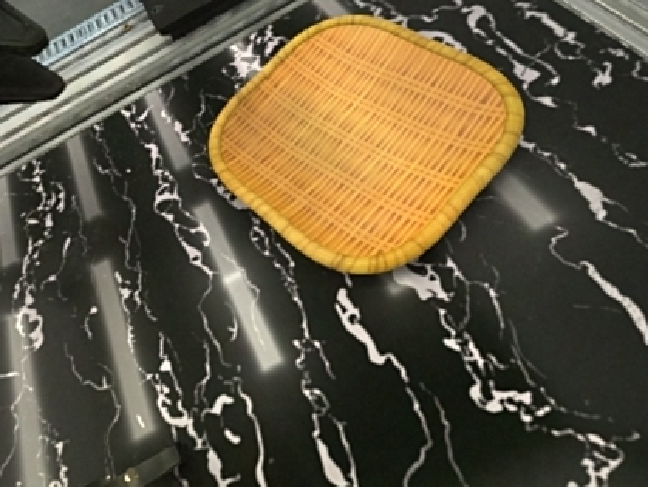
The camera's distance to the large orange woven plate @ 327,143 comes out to eleven inches.
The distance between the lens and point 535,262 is eleven inches.
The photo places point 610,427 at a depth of ten inches.
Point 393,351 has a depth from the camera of ten inches.
